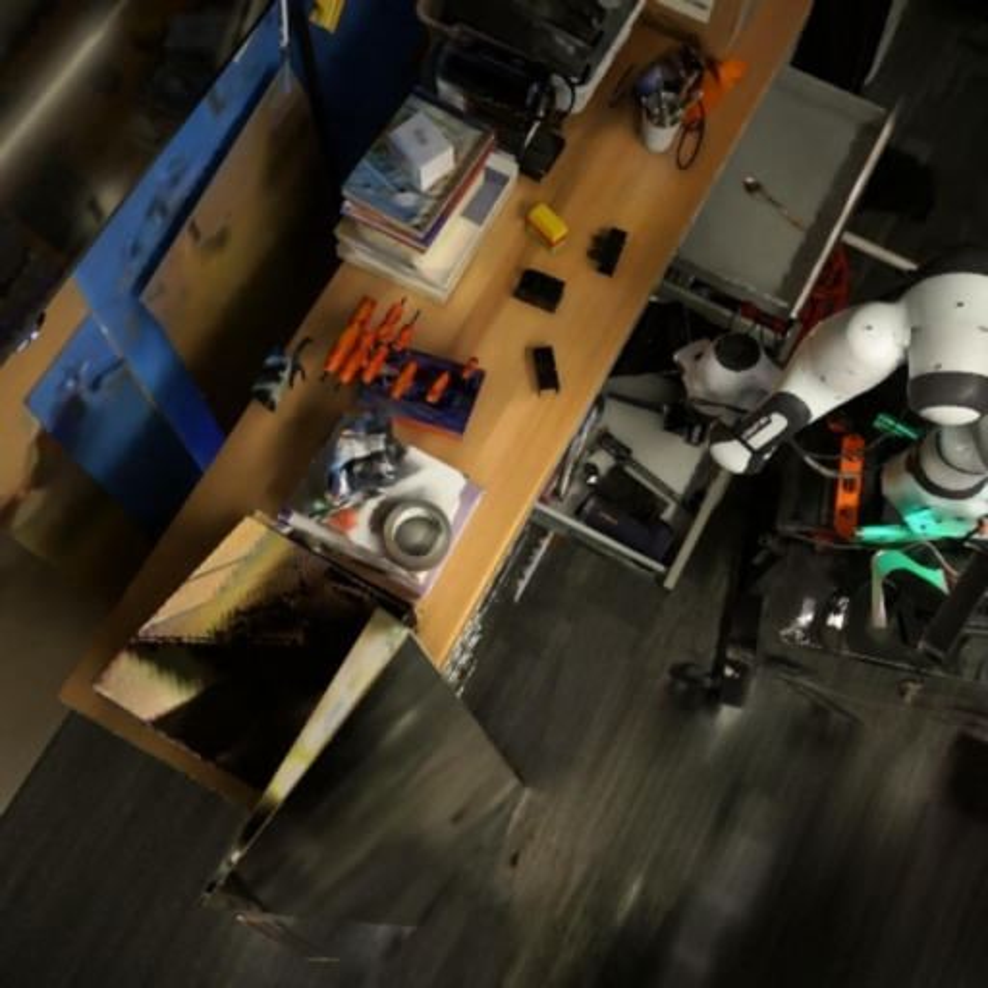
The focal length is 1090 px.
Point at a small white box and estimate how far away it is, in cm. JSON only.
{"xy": [427, 168], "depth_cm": 174.7}
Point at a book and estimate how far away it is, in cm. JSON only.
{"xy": [396, 203], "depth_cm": 178.8}
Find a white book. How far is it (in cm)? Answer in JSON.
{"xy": [439, 271], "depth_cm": 187.5}
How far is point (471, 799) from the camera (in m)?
2.18
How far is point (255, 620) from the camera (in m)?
1.54
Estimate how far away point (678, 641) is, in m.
2.70
